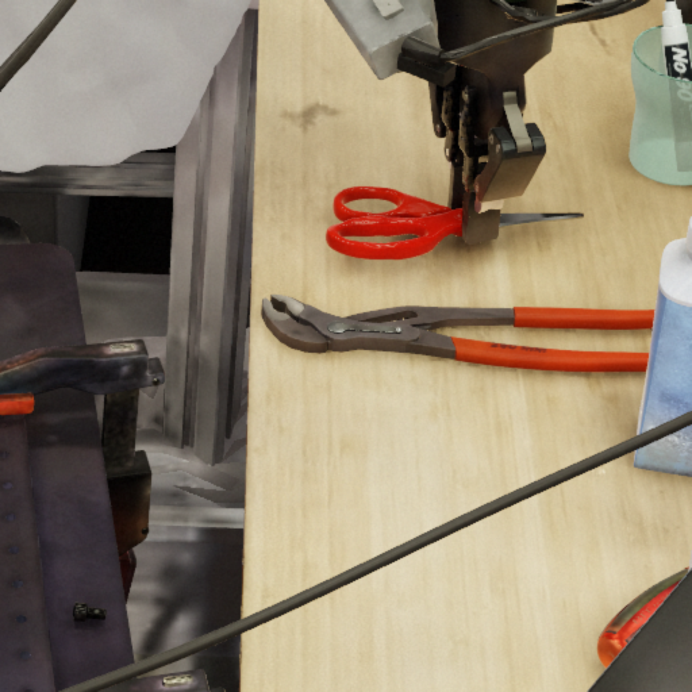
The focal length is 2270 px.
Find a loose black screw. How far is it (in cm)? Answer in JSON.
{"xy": [81, 614], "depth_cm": 112.1}
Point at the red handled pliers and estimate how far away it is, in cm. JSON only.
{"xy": [406, 334], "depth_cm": 128.7}
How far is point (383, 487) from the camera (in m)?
1.197
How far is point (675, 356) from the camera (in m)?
1.172
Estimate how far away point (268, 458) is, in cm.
120.9
